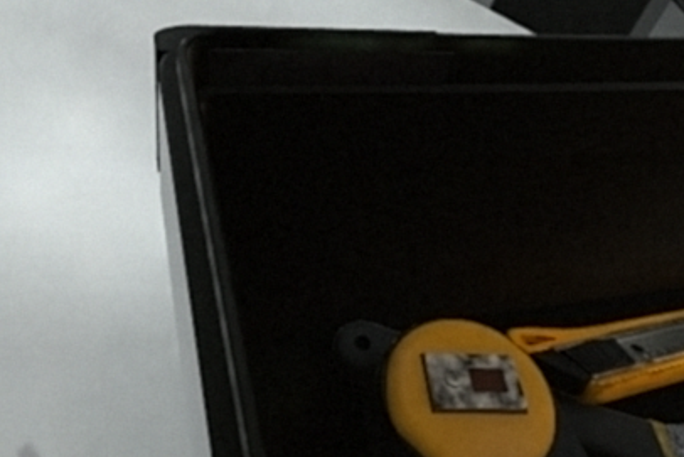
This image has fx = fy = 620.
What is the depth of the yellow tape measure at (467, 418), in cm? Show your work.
True span ≈ 6.9 cm
Edge pixels: (364, 413), (569, 423)
Apparent span = √((569 − 364)² + (423 − 413)²) = 205 px
Depth = focal length × true span ÷ apparent span = 620 × 6.9 ÷ 205 = 20.9 cm
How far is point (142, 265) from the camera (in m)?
0.283
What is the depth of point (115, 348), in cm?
25.3
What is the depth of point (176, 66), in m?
0.148
